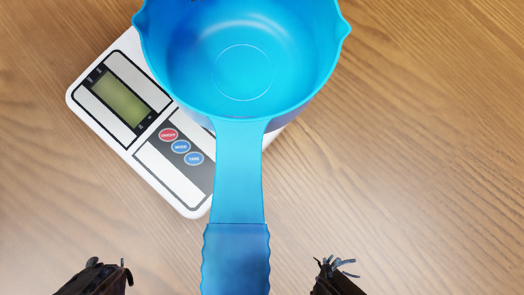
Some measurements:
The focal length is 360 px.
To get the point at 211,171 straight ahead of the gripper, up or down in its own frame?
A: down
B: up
A
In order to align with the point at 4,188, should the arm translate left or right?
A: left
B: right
A
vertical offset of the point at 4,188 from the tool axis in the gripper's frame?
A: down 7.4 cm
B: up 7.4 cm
A
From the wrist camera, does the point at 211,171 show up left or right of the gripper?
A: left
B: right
A
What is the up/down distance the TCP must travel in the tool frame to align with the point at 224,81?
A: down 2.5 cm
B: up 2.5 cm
B
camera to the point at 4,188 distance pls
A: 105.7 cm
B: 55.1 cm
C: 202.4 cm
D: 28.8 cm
D
